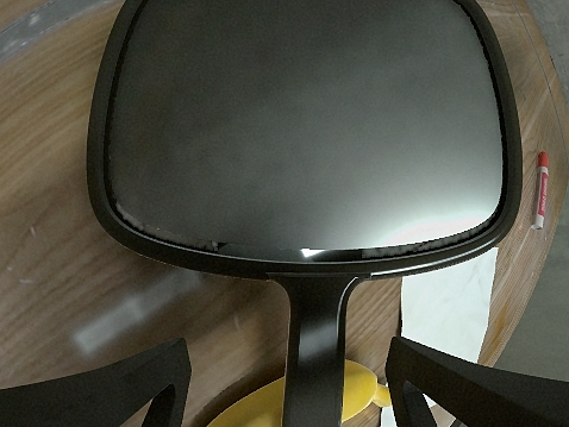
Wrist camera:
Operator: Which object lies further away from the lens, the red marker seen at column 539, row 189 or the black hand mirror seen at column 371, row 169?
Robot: the red marker
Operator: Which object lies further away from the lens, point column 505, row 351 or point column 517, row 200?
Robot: point column 505, row 351
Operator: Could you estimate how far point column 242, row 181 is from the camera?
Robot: about 9.9 cm
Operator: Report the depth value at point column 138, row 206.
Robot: about 9.9 cm
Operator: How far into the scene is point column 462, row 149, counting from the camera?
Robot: about 9.9 cm
